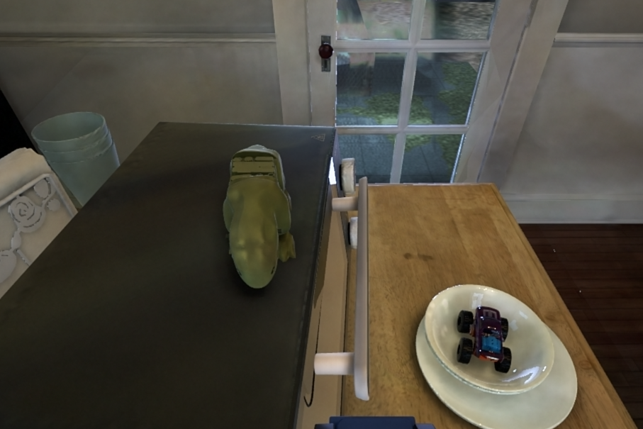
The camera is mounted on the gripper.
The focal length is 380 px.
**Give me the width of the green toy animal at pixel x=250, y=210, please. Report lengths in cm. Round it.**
5 centimetres

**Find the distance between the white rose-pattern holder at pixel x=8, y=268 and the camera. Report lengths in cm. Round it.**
42 centimetres

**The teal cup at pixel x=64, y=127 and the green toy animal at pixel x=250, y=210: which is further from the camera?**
the teal cup

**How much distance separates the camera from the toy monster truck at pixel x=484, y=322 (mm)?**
408 millimetres

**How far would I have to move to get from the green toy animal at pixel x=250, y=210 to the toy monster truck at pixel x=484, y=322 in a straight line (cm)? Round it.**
29 centimetres

